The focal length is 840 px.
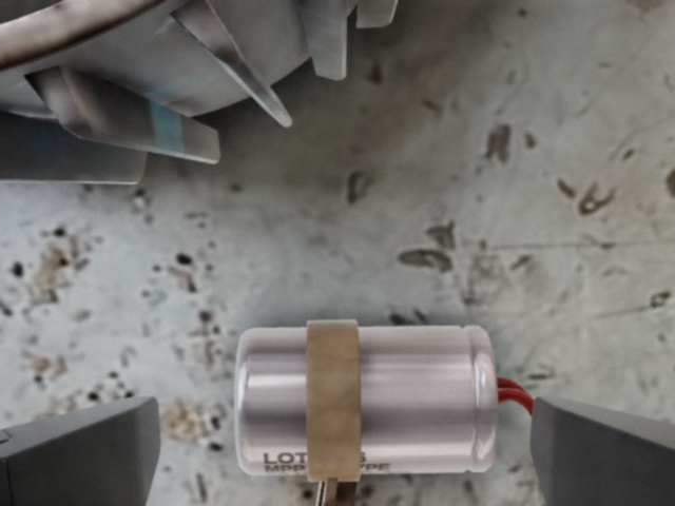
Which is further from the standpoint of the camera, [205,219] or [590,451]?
[205,219]

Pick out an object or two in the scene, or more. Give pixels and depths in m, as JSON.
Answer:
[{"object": "electrical component", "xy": [394, 417], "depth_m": 0.155}]

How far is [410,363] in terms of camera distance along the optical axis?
0.517ft

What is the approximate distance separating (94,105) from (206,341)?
0.346 ft

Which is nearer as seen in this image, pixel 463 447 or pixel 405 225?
pixel 463 447

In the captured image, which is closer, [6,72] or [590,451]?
[6,72]

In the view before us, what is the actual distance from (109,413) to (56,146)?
0.039 meters

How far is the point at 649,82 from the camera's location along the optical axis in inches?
7.01

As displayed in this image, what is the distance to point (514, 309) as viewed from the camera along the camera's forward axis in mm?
183

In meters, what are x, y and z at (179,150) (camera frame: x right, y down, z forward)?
(-0.023, -0.015, 0.122)

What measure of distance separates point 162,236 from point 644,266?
104mm

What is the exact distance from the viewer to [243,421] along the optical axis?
0.155 m

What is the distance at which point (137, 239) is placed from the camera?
0.180 m

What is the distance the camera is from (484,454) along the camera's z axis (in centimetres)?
15.8

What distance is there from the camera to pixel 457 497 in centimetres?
18.7

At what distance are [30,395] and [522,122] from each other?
0.121m

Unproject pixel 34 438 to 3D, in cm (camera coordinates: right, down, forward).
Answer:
(-3.7, 2.2, 10.2)

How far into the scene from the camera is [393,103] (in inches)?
7.00
